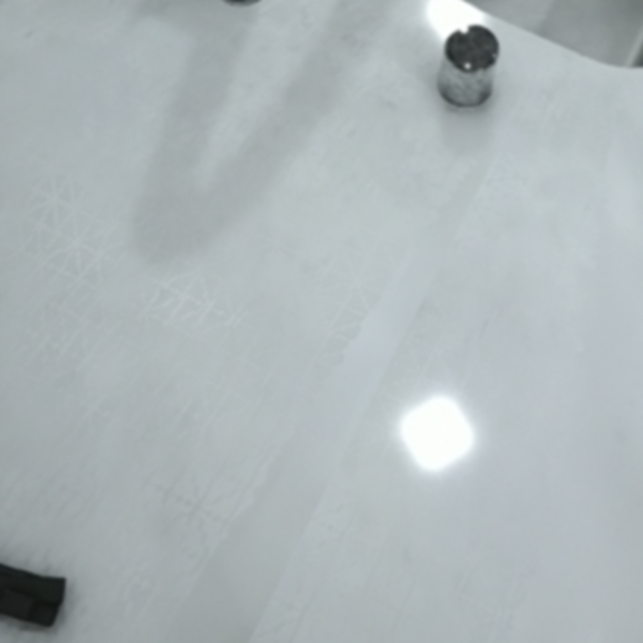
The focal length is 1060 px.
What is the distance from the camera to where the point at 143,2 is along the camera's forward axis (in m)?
0.874

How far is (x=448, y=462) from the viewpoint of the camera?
2.503ft

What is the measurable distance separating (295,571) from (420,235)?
0.854 ft

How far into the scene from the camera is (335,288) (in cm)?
80.1

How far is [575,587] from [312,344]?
252mm

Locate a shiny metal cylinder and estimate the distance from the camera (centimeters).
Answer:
(469, 44), 77.1 centimeters

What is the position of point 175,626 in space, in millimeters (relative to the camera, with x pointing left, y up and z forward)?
(97, -204, 749)

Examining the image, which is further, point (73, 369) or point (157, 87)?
point (157, 87)

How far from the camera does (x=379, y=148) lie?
0.827 metres

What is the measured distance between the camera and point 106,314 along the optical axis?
0.808 meters

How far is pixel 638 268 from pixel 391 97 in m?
0.236

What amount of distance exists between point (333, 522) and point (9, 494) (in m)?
0.228

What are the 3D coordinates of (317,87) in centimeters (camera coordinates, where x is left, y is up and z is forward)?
(0.3, 18.8, 84.4)

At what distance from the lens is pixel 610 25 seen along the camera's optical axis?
43.39 inches

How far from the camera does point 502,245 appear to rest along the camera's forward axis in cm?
80.0

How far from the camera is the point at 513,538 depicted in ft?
2.450
